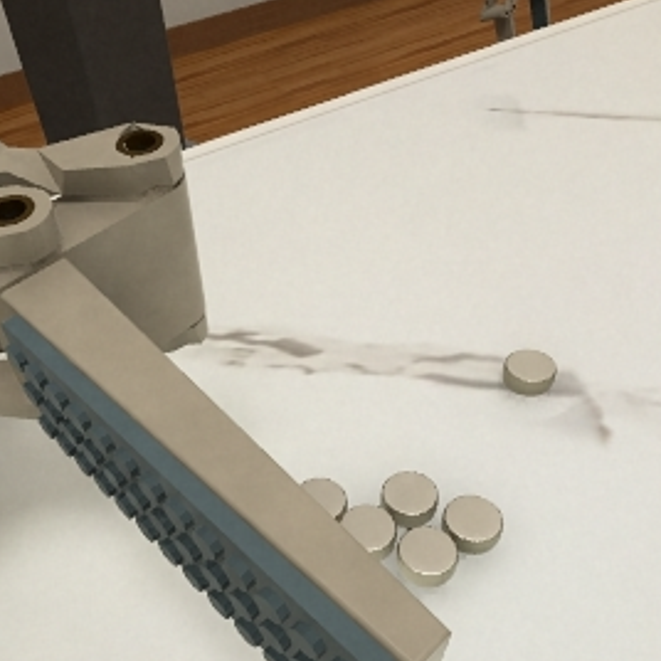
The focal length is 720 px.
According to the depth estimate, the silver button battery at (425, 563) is 13.4 cm from the camera.
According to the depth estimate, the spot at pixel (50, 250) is 8.0 cm from the camera.
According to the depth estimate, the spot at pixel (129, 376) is 6.8 cm from the camera.
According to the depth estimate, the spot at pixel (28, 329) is 7.4 cm from the camera.
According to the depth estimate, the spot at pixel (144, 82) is 81.6 cm from the camera.
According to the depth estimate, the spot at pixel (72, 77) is 76.6 cm from the camera.
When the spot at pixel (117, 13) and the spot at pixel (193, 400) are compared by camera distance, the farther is the spot at pixel (117, 13).
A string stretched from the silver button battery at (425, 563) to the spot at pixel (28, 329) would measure 9.0 cm.
